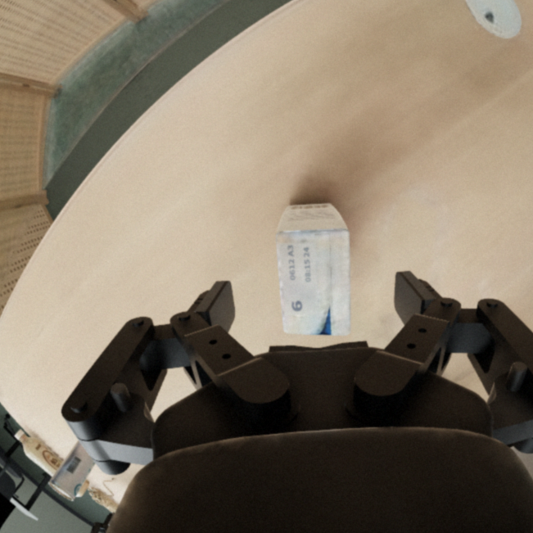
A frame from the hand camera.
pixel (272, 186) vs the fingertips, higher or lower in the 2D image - Higher.
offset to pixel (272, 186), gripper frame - Left 0.033 m / up 0.047 m / forward 0.106 m.
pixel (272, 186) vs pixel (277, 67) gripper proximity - Pixel (272, 186).
